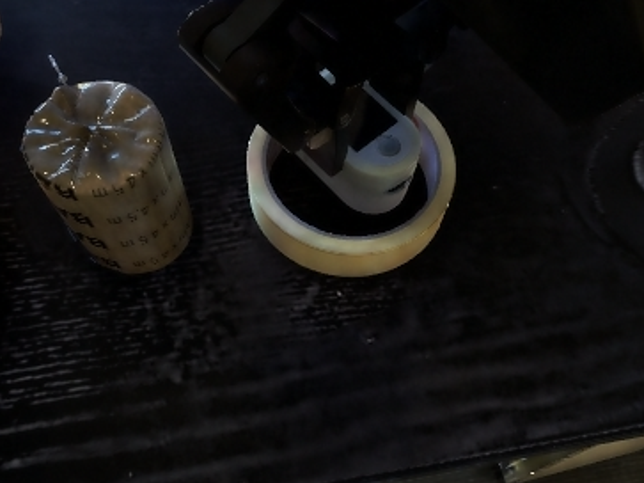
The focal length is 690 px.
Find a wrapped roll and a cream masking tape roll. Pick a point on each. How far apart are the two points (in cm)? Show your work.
Wrapped roll: pixel (121, 180), depth: about 24.3 cm
Cream masking tape roll: pixel (259, 153), depth: about 31.0 cm
Gap in the image plane: about 4.7 cm
Depth gap = 31.0 - 24.3 = 6.7 cm
Total distance = sqrt(gap in the image plane^2 + depth gap^2) = sqrt(4.7^2 + 6.7^2) = 8.2 cm
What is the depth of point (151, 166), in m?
0.248
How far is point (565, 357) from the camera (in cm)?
30.4
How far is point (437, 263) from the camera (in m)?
0.319
